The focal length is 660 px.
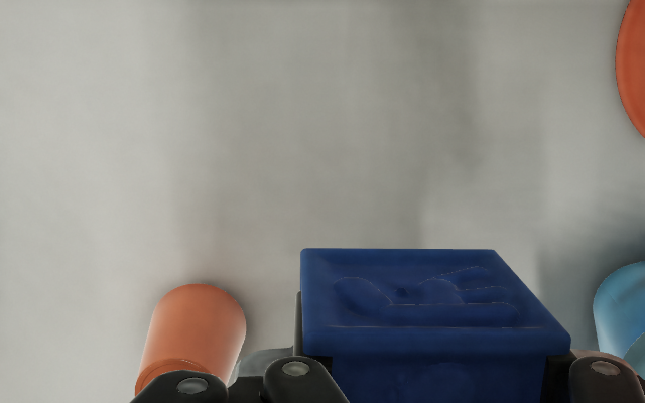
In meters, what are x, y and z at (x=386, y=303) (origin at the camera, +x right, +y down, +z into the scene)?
(0.014, 0.023, 0.147)

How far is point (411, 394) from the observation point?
13.4cm

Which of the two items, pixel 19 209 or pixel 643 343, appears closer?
pixel 643 343

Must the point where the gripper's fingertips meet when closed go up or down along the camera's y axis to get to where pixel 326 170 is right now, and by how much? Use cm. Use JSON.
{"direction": "up", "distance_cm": 4.3}

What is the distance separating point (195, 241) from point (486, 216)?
0.404ft

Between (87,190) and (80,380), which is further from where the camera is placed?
(80,380)

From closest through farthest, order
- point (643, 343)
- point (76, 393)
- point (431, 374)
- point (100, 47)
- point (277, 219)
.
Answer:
1. point (431, 374)
2. point (643, 343)
3. point (100, 47)
4. point (277, 219)
5. point (76, 393)

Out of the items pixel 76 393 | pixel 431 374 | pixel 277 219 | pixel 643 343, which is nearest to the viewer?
pixel 431 374

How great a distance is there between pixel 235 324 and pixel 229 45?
0.113 m

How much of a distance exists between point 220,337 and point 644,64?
19.5 centimetres

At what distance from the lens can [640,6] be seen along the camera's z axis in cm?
25.3

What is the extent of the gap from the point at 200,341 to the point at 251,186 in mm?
66

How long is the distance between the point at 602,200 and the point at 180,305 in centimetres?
18.0

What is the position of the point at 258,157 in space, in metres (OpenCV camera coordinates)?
(-0.026, -0.018, 0.270)

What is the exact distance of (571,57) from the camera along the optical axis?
26.2 centimetres

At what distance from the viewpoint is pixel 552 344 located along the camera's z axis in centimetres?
13.2

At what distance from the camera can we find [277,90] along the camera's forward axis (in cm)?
26.2

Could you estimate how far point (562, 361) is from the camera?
13.2 cm

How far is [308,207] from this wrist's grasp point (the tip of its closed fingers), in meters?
0.114

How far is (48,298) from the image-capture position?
0.936 ft

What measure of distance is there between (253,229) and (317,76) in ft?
0.226

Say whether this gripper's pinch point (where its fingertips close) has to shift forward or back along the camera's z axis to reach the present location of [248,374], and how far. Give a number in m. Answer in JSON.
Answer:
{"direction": "back", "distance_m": 0.041}

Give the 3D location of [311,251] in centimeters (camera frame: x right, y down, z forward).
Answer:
(-0.3, 1.3, 17.7)

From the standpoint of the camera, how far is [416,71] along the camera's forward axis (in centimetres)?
26.1

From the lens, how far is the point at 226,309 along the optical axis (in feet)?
0.903

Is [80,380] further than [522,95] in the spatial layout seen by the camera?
Yes

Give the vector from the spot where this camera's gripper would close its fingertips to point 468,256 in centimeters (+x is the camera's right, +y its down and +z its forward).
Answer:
(1.8, -1.6, 0.8)
